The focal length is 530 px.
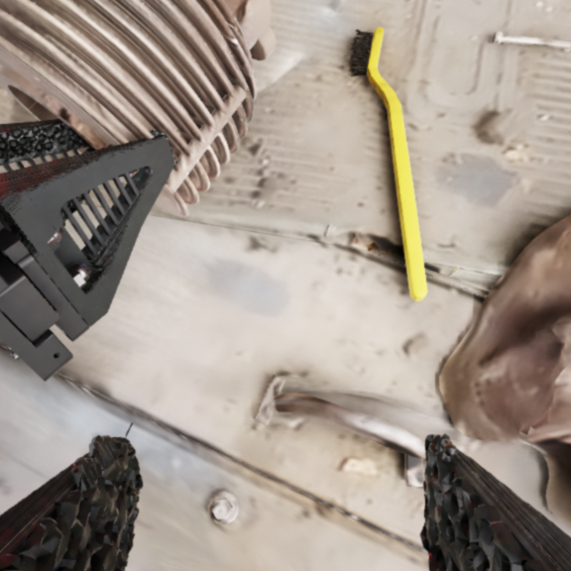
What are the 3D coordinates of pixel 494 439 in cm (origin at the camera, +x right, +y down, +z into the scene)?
(10.5, 7.7, 27.0)

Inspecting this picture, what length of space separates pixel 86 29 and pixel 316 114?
0.492 ft

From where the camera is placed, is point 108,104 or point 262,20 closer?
point 108,104

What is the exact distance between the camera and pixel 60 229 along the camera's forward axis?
0.620 feet

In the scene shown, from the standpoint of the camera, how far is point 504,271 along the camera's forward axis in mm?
289

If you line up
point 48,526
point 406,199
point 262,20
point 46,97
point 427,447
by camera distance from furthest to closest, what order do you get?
point 406,199
point 262,20
point 46,97
point 427,447
point 48,526

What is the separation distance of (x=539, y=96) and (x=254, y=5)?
0.177m

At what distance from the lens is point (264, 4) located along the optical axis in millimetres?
261

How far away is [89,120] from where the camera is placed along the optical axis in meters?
0.213

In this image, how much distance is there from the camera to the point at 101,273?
213 mm

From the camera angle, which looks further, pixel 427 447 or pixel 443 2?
pixel 443 2

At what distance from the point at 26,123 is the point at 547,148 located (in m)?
0.274

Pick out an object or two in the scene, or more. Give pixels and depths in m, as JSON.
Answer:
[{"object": "curved metal bracket", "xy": [413, 475], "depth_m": 0.264}, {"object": "metal fastener", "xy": [558, 45], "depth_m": 0.312}, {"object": "yellow handled wire brush", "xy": [363, 47], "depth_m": 0.320}, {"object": "small bolt", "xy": [225, 513], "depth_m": 0.269}, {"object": "finned engine cylinder", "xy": [84, 32], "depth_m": 0.210}]

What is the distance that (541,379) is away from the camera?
10.23 inches

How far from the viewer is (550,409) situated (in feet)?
0.820

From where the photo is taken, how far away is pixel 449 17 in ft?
1.074

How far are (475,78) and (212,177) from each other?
0.171 meters

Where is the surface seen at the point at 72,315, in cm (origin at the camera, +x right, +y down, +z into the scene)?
(-8.2, 1.1, 20.5)
